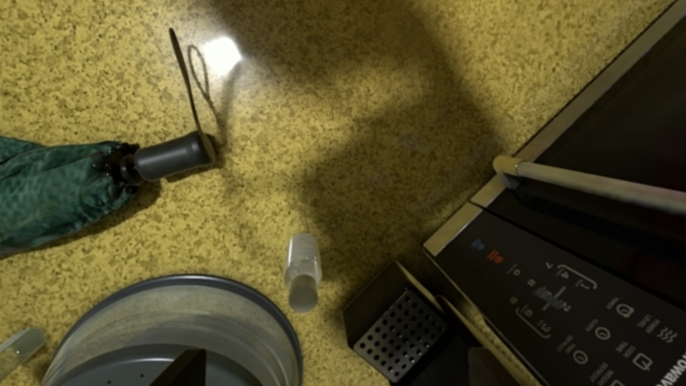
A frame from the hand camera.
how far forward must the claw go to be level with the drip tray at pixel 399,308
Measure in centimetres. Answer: Approx. 19.1 centimetres.
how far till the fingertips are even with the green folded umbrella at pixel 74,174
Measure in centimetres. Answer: Approx. 11.0 centimetres.
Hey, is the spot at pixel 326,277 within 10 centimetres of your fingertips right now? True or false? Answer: False.
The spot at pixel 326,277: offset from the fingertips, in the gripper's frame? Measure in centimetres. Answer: 2.2 centimetres to the left; 4.3 centimetres down; 23.1 centimetres forward.
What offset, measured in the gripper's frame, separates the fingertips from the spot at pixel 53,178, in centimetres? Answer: 23.1 centimetres to the left; 7.0 centimetres up; 10.7 centimetres forward.
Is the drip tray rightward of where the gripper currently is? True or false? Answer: True.
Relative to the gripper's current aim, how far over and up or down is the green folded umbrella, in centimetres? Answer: 21.8 centimetres to the left; 7.3 centimetres up.
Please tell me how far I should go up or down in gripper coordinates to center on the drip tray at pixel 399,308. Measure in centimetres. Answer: 6.1 centimetres down.
